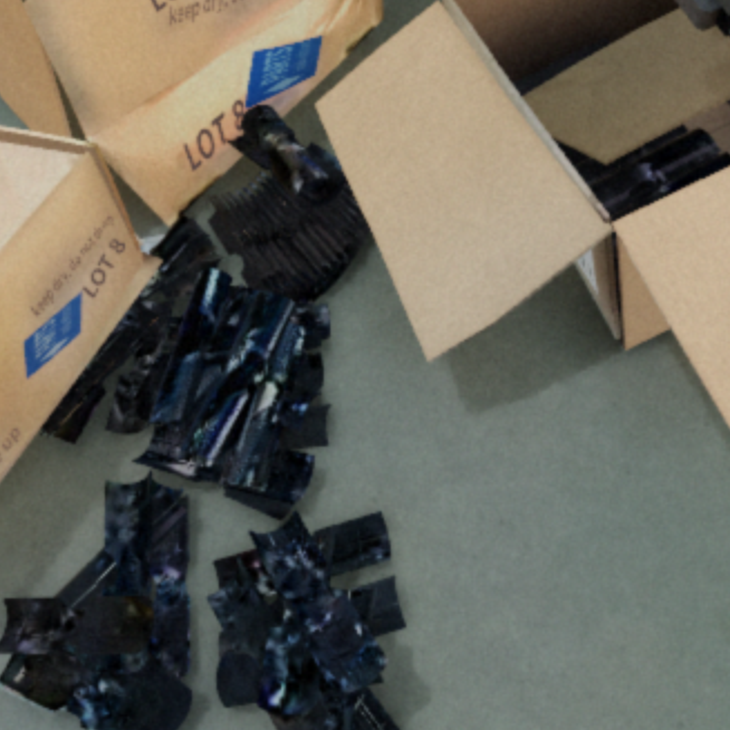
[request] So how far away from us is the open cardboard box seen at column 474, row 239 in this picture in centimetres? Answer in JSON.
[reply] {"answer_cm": 64.2}
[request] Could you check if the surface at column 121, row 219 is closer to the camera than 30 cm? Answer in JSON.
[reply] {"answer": false}
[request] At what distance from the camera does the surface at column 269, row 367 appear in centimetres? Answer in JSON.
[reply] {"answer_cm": 71.6}
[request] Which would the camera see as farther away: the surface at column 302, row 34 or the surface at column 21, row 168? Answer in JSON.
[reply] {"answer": "surface at column 302, row 34"}
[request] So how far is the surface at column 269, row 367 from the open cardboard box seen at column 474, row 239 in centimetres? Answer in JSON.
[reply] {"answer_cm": 17.7}
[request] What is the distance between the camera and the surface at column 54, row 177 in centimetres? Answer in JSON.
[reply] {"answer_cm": 64.1}
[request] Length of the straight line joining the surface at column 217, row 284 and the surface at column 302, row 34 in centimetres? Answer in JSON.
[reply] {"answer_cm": 24.6}
